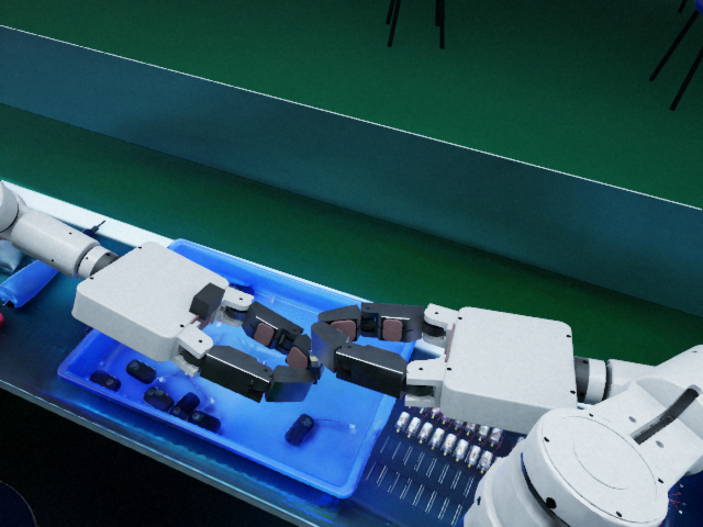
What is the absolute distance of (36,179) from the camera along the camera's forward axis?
1.159m

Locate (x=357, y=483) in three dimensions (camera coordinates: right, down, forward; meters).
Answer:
(0.007, 0.264, 0.705)

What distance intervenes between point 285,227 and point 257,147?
26.2 centimetres

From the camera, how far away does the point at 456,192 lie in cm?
117.3

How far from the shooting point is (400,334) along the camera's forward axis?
0.683 m

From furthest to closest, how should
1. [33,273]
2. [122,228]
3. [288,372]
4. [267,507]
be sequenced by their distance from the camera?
[122,228]
[33,273]
[267,507]
[288,372]

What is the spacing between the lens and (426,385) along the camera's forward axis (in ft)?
1.937

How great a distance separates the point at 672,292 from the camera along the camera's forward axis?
1003mm

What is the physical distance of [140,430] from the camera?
79.2 centimetres

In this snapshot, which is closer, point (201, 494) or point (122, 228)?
point (122, 228)

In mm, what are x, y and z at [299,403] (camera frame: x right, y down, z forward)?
(-73, 197, 825)

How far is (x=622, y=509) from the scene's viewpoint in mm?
324

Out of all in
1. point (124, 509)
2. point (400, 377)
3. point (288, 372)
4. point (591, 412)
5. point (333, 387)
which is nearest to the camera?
point (591, 412)

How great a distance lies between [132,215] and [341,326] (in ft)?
1.969

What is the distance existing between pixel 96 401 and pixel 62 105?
2.697 feet

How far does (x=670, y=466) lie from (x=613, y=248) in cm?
77.5

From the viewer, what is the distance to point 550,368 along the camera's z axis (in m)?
0.597

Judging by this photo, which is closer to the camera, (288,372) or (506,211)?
(288,372)

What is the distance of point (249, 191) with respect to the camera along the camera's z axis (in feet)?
3.793

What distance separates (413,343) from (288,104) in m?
0.763

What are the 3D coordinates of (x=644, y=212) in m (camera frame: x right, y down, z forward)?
(0.574, -0.100, 1.150)

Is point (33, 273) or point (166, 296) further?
point (33, 273)

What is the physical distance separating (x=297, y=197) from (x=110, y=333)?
0.557 m
